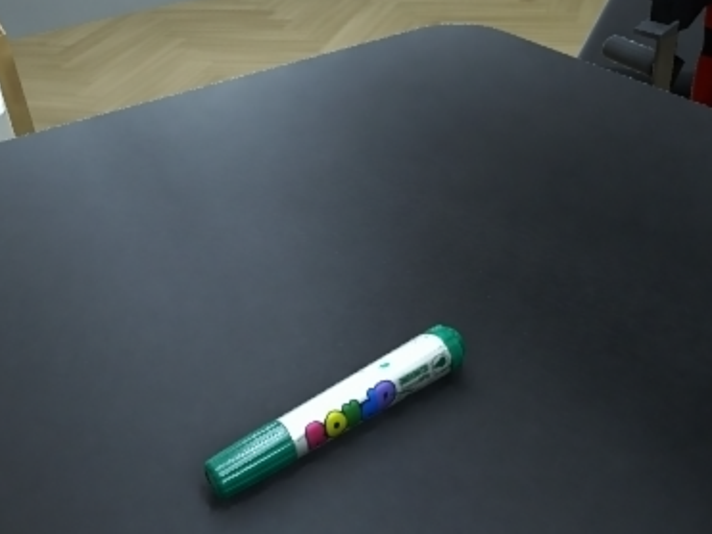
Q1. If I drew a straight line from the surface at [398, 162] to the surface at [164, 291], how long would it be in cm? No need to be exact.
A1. 18

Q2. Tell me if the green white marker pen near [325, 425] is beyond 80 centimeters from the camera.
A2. no

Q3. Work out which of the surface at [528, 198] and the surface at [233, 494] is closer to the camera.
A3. surface at [233, 494]

